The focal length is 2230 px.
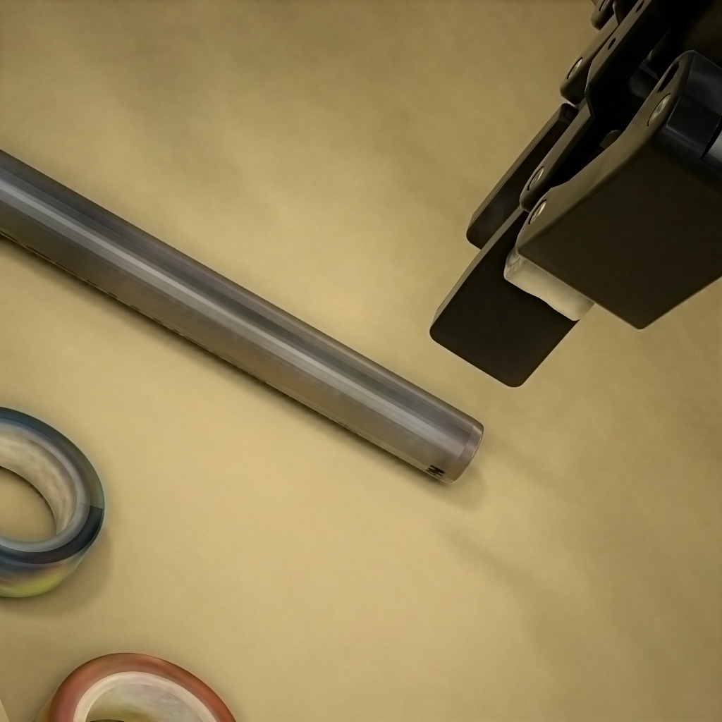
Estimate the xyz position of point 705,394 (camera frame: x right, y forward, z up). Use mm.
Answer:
(86, 555, -8)

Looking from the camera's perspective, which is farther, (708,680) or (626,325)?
(626,325)

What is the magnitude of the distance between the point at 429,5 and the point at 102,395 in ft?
0.65

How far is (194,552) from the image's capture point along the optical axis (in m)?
0.44

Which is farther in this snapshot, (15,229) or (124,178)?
(124,178)

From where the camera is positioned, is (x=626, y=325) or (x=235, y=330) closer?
(x=235, y=330)

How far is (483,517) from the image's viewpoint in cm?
48.6

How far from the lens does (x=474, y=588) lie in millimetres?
471

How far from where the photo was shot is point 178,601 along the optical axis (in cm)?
42.9

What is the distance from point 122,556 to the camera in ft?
1.41

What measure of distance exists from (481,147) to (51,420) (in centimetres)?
17.6

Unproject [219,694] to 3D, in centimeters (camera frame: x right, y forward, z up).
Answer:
(-2.7, 41.9, -6.3)

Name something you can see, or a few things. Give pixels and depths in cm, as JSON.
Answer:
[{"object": "small blue tape roll", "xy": [49, 460], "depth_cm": 42.4}]

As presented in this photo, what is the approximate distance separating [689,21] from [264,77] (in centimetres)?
18.9

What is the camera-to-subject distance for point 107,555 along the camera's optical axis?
0.43m

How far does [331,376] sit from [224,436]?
26 mm

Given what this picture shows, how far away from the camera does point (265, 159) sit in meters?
0.53

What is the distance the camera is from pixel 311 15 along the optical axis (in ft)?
1.90
